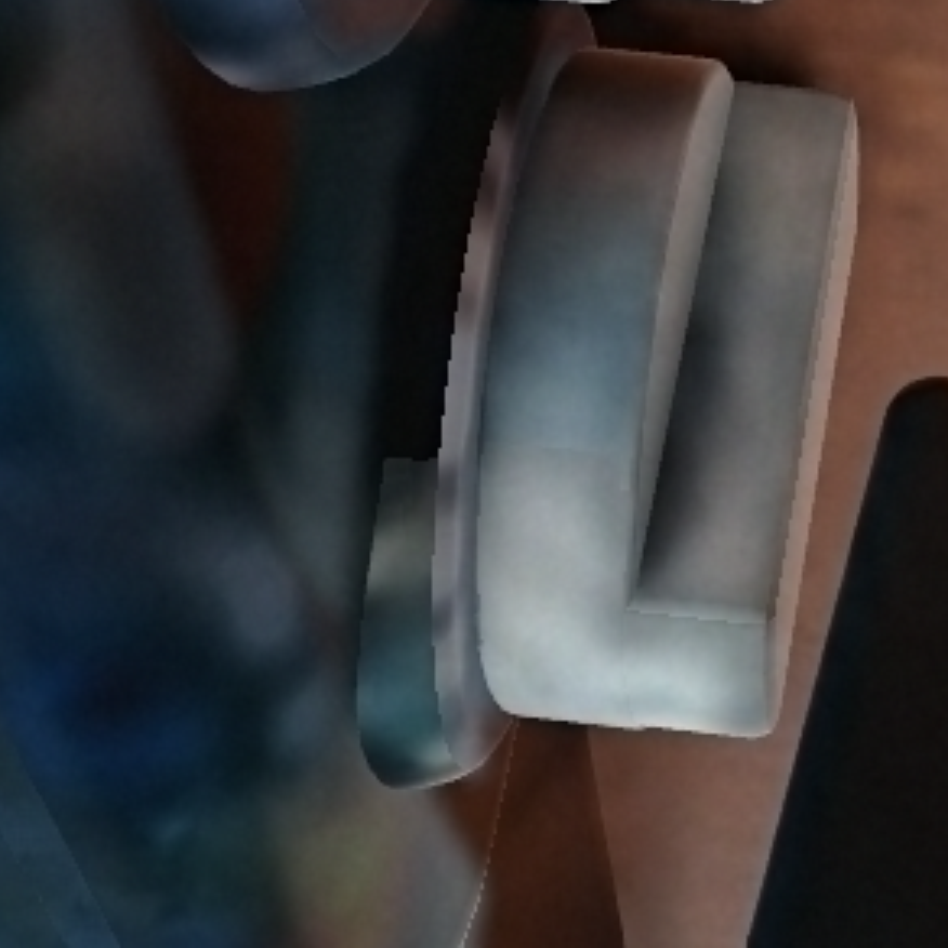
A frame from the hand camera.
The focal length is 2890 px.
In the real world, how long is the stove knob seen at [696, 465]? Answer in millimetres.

27 millimeters

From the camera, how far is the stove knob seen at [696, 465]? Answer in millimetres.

114 millimeters

